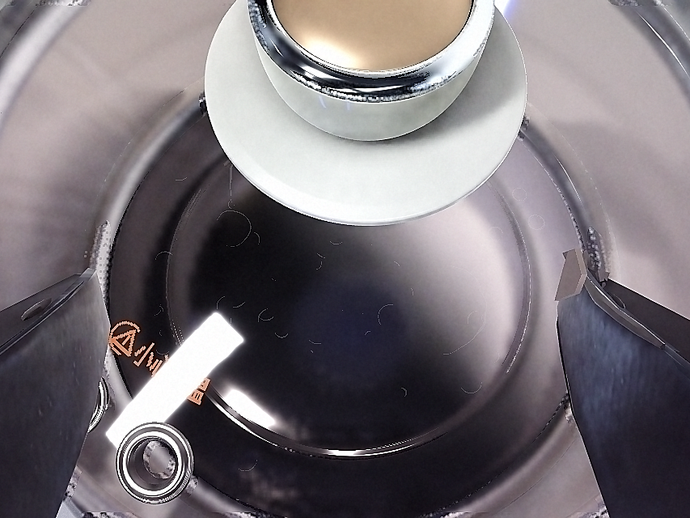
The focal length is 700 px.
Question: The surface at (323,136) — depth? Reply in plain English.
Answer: 0.142 meters.

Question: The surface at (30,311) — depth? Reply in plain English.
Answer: 0.077 meters.

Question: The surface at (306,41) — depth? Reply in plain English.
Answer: 0.121 meters.

